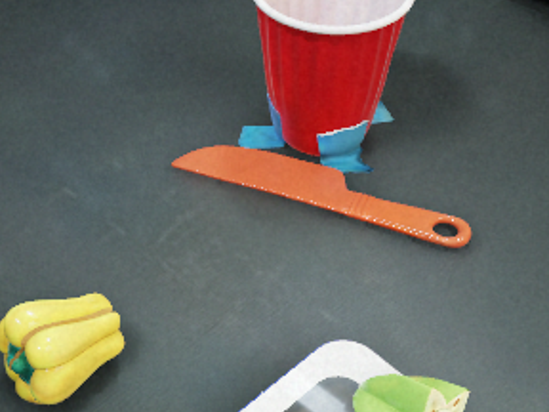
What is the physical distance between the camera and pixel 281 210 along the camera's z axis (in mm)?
534

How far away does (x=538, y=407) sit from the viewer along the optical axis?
435mm

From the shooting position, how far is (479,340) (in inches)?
18.30

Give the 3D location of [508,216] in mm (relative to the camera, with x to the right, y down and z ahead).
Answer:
(150, 7, 536)

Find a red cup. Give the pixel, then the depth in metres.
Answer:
[323,16], 0.578 metres

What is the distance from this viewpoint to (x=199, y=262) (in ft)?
1.642

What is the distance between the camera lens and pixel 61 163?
56.0 centimetres

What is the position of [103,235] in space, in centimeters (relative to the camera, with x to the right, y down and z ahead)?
(-10.6, 1.9, 51.4)

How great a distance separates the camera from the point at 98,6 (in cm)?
69.8

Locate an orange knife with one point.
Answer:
[408, 222]

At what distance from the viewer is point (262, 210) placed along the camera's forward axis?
53.4cm

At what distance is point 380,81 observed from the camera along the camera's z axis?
1.745ft

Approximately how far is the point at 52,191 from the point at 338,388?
246 mm
